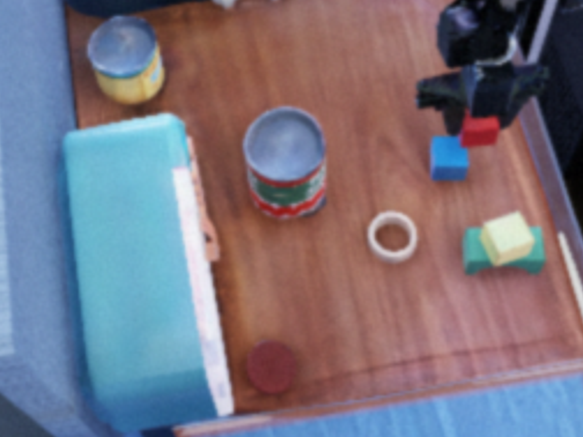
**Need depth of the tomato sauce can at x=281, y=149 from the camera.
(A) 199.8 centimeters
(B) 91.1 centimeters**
(B) 91.1 centimeters

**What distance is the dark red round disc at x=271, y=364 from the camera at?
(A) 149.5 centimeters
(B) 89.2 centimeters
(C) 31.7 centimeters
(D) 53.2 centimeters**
(B) 89.2 centimeters

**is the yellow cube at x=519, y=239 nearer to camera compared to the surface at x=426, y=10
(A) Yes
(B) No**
(A) Yes

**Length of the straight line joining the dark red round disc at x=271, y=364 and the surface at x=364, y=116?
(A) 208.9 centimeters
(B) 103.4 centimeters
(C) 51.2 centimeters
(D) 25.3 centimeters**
(D) 25.3 centimeters

